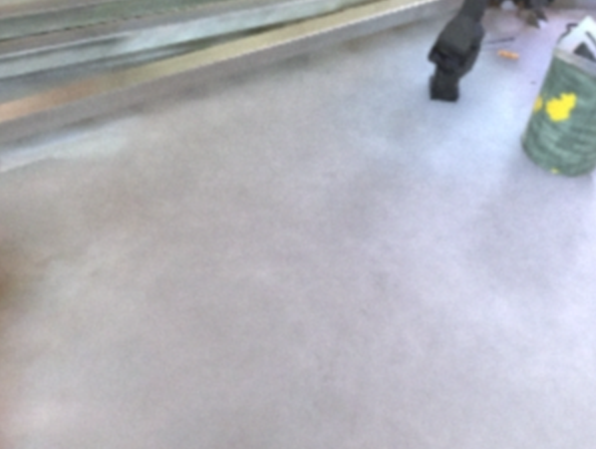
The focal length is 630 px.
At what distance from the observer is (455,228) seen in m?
1.09

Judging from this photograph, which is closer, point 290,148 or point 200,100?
point 290,148

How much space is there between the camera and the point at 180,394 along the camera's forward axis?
89.8 centimetres

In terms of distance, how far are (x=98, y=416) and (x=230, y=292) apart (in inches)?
9.45

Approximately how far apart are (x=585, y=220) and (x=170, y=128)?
0.80 metres

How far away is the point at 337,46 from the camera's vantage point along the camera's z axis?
4.677 ft

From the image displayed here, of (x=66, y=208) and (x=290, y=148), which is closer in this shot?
(x=66, y=208)

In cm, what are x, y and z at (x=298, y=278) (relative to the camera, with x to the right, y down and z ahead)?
(0.2, 8.4, 101.9)

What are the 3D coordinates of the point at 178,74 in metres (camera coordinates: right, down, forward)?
(-0.227, -0.287, 1.224)

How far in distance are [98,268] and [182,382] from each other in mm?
238

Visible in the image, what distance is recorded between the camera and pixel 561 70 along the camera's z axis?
105.5 cm

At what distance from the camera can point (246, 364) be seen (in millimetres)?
926

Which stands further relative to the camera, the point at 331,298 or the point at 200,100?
the point at 200,100

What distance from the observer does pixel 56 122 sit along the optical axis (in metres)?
1.18

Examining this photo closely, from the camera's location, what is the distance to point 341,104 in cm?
129.4

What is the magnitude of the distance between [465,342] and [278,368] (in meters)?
0.28

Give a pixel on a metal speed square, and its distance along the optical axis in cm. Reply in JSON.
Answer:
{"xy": [573, 42], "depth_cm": 105.4}

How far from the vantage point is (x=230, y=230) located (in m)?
1.08
